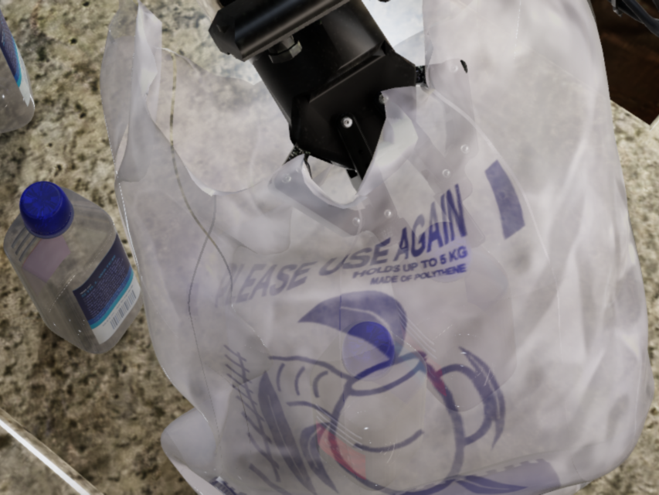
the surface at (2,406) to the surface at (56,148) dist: 0.7 feet
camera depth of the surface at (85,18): 4.5 feet
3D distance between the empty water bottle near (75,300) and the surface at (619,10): 1.3 feet
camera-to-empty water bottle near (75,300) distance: 3.8 feet
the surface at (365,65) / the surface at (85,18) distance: 1.3 feet
